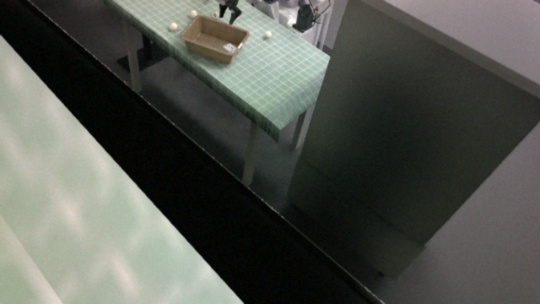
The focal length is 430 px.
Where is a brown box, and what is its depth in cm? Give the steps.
Position in the image: (229, 40)
Edges: (184, 28), (241, 48)
Size in pixels = √((241 − 184)² + (48 − 28)²) = 60 px
Actual size ≈ 31.4 cm
Depth = focal length × actual size ÷ size in pixels = 430 × 31.4 ÷ 60 = 225.0 cm
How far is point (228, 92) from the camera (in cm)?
208.9
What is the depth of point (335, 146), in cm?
194.6
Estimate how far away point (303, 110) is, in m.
2.106
